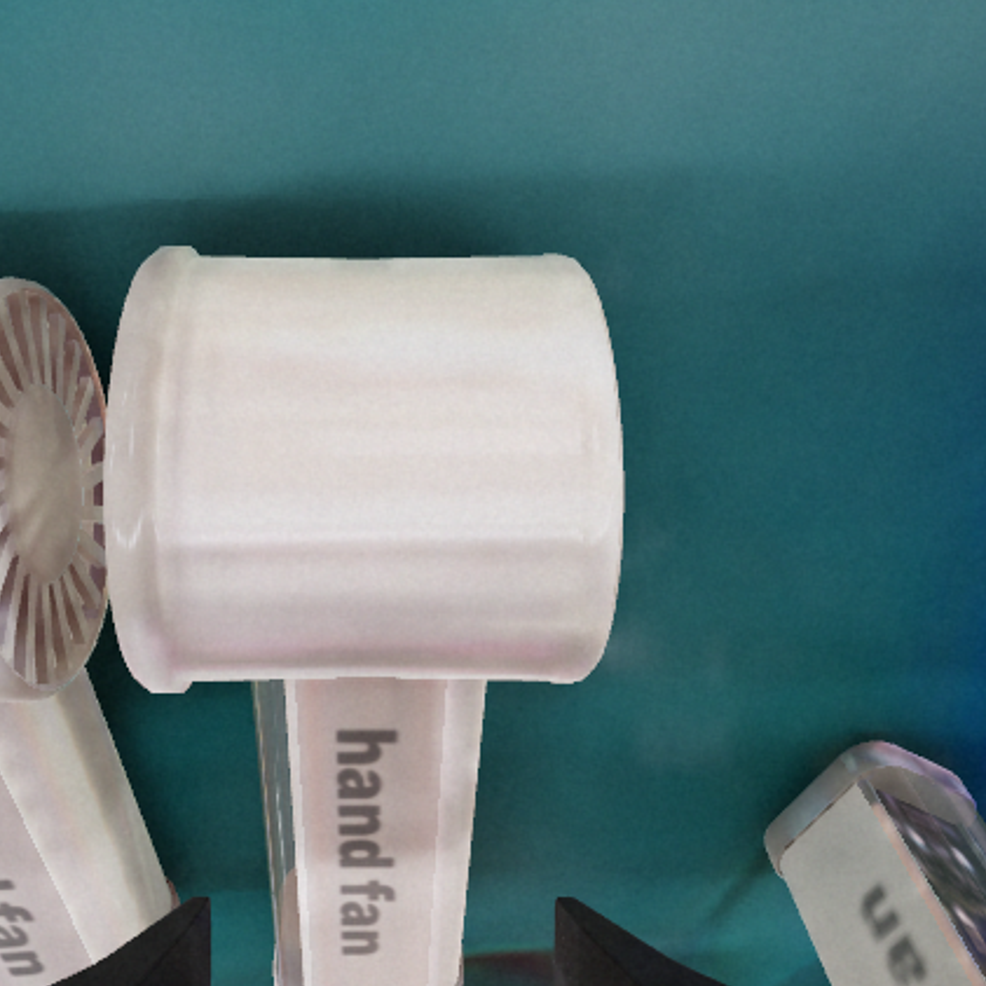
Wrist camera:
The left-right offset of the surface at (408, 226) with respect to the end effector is 0.4 cm right.
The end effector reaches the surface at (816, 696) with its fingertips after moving 8.7 cm right, 1.6 cm up and 4.9 cm forward.
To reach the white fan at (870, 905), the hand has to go right.
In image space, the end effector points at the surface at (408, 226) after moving up.
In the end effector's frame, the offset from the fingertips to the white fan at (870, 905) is 9.0 cm right, 1.6 cm down and 3.2 cm forward.
